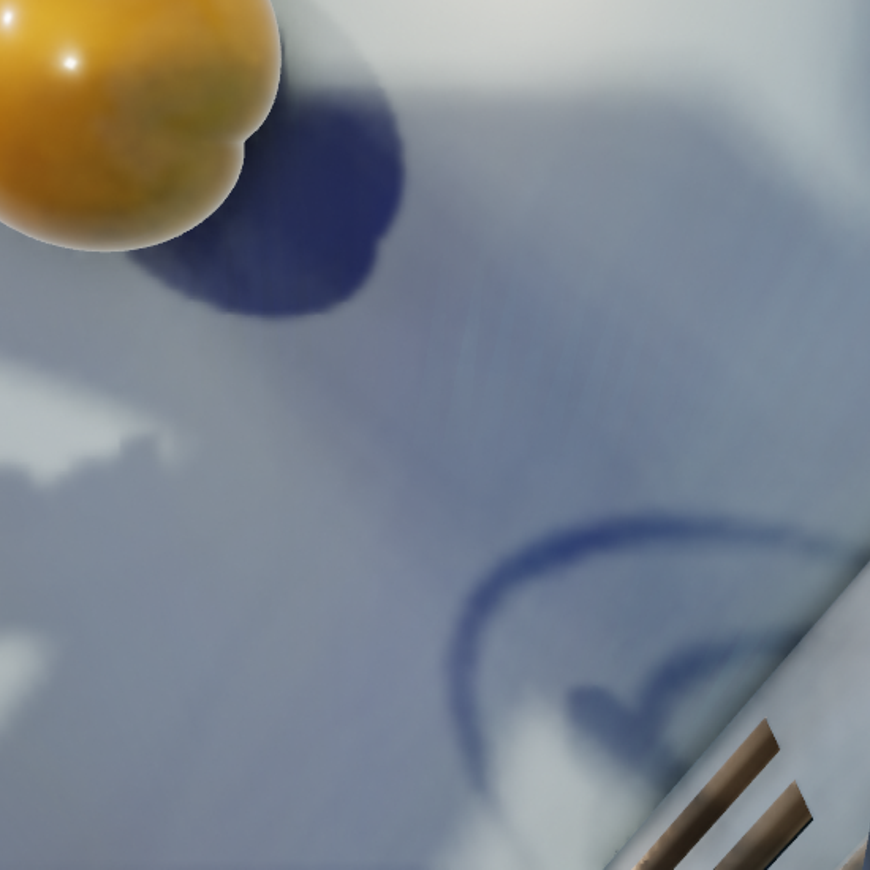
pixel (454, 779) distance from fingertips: 15.3 centimetres.
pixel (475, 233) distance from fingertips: 11.8 centimetres.
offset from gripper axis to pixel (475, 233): Right by 1.2 centimetres / up by 2.8 centimetres.
